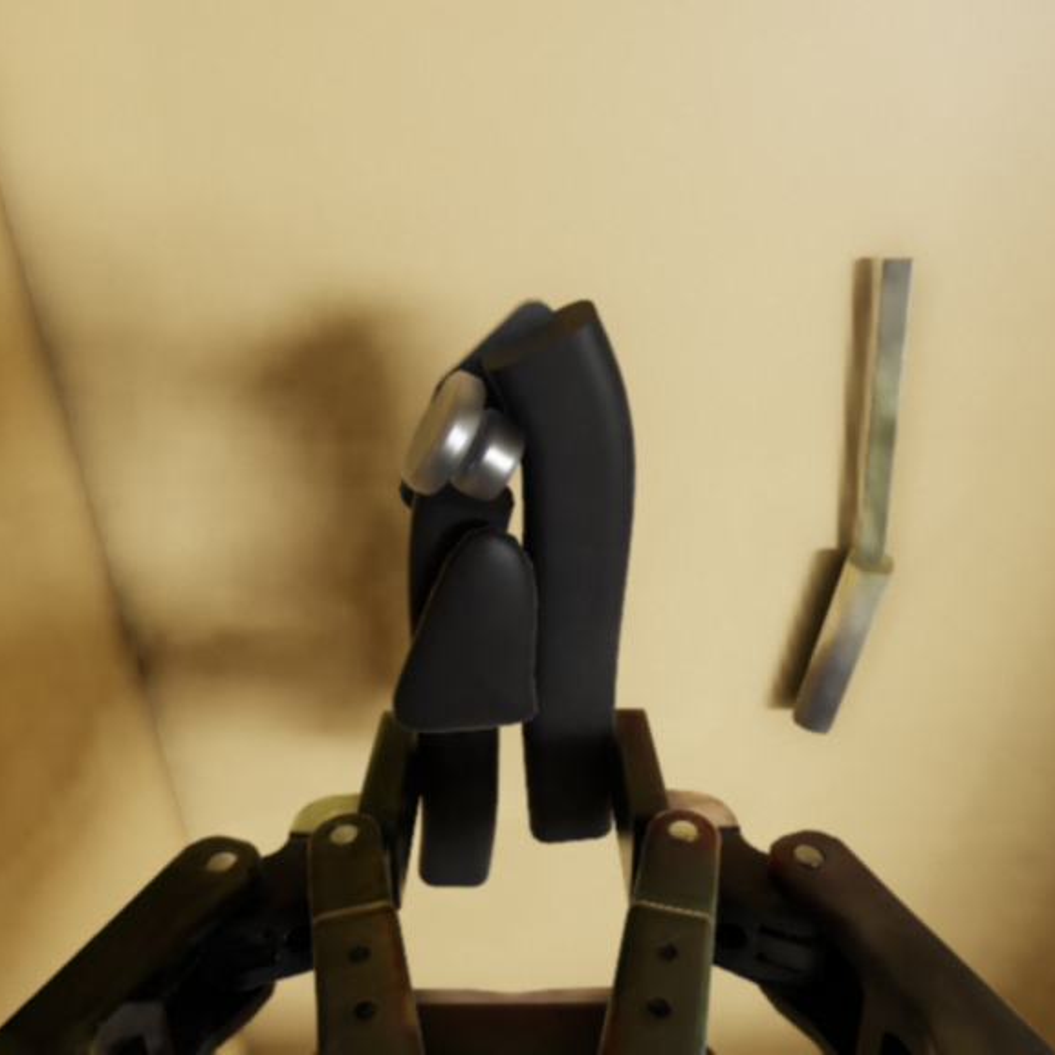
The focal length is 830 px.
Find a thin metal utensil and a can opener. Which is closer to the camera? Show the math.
Thin metal utensil: pixel (828, 676), depth ≈ 22.4 cm
Can opener: pixel (469, 643), depth ≈ 14.1 cm
Depths: 14.1 < 22.4
Closer: can opener
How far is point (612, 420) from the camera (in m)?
0.13
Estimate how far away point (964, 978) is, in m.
0.11
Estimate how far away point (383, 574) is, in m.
0.22
